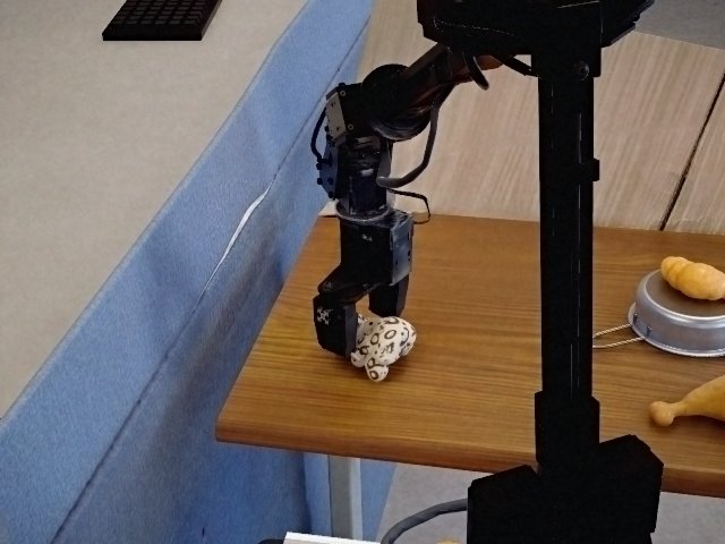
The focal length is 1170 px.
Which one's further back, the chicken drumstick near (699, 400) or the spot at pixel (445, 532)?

spot at pixel (445, 532)

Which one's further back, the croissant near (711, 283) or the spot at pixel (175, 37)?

spot at pixel (175, 37)

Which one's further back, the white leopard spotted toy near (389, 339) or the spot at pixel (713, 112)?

spot at pixel (713, 112)

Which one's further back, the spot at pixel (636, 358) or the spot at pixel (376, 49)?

spot at pixel (376, 49)

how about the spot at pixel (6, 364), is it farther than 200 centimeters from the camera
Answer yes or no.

no

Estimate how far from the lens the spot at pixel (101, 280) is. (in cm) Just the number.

99.6

